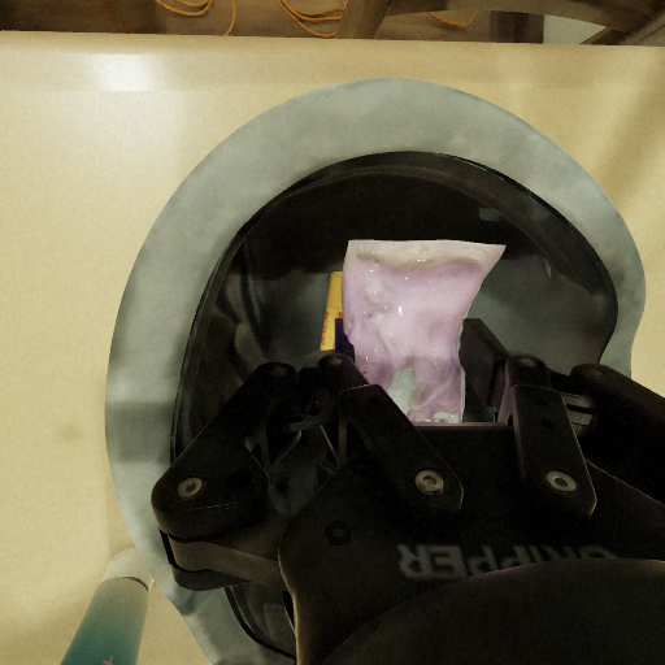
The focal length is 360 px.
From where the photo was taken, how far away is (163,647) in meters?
0.267

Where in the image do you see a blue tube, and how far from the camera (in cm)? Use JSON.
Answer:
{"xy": [109, 630], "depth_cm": 19.0}

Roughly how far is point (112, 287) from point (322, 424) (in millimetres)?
157

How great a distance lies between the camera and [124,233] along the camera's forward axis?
201 mm

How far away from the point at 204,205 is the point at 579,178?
117 millimetres

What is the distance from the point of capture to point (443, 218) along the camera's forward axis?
0.172 m

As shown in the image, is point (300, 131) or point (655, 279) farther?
point (655, 279)

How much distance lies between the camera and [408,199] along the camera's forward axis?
16.1cm

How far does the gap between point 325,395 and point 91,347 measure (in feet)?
0.540

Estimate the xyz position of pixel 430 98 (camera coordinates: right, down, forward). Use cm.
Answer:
(2.8, -6.7, 10.5)

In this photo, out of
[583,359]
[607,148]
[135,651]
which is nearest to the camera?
[583,359]

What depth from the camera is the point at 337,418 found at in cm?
12.5

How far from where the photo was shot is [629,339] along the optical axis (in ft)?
0.495

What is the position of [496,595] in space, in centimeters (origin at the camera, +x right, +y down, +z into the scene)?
(1.7, 2.7, 3.7)

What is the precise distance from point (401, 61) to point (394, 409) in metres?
0.221

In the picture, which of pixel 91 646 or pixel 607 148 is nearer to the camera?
pixel 91 646

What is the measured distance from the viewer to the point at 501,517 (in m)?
0.071

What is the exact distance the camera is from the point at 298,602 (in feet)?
0.198
